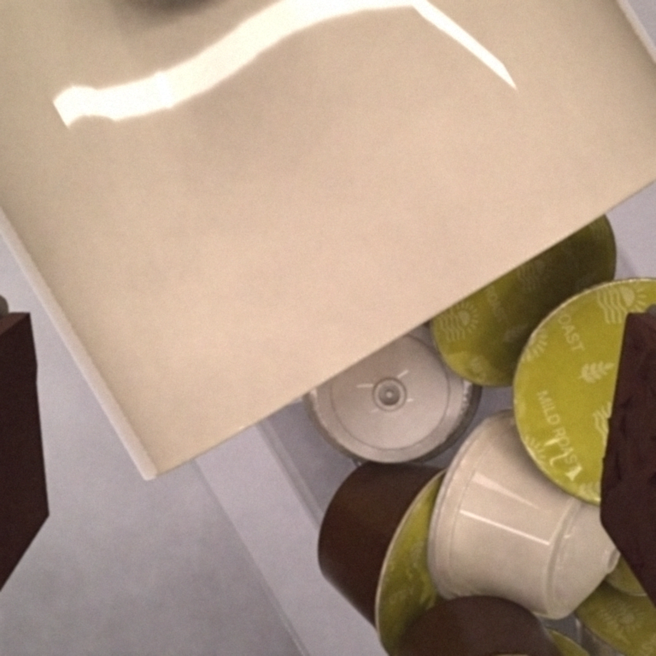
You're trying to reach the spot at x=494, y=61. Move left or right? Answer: right
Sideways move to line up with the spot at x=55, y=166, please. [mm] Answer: 43 mm to the left
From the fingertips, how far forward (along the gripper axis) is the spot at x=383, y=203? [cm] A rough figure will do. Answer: about 4 cm
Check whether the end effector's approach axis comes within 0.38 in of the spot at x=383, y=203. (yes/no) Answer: no
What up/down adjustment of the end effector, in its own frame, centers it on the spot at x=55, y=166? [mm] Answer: 23 mm up
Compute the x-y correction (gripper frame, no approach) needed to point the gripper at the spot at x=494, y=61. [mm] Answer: 25 mm to the right, then 39 mm up
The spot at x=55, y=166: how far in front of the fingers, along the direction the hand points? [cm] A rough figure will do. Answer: about 5 cm
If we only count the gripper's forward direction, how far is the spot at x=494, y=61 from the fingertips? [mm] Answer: about 41 mm
